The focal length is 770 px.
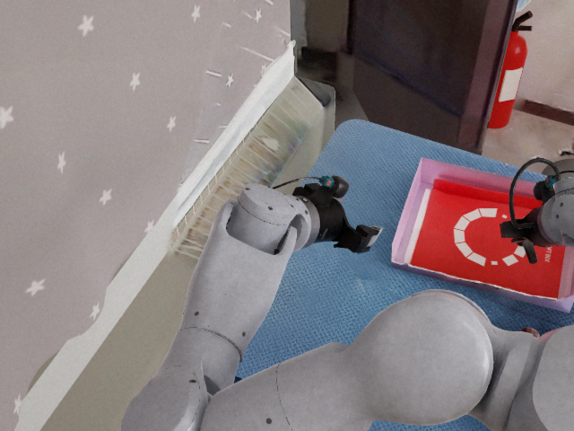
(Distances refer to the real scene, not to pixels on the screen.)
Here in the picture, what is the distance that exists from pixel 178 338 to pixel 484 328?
35.7cm

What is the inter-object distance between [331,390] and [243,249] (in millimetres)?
280

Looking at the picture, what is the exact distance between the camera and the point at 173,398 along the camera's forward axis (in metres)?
0.792

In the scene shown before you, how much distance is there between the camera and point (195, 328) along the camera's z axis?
883mm

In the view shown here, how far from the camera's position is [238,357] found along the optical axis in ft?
2.938

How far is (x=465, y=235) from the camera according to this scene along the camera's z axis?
4.759 feet

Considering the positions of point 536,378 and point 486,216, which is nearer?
point 536,378

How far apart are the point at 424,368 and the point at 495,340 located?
0.074m

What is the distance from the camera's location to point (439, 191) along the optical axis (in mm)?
1517

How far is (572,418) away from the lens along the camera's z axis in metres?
0.627

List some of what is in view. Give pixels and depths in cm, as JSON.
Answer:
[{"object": "open cardboard box", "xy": [404, 235], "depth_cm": 145.9}]

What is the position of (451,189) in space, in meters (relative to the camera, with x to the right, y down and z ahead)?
(0.322, -0.050, 1.511)

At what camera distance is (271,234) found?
3.286 feet

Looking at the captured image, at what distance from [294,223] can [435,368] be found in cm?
42.7

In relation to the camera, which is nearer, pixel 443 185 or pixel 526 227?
pixel 526 227

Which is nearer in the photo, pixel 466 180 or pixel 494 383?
pixel 494 383

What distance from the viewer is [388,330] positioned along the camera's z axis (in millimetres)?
693

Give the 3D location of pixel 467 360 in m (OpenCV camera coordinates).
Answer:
(0.157, 0.126, 0.671)
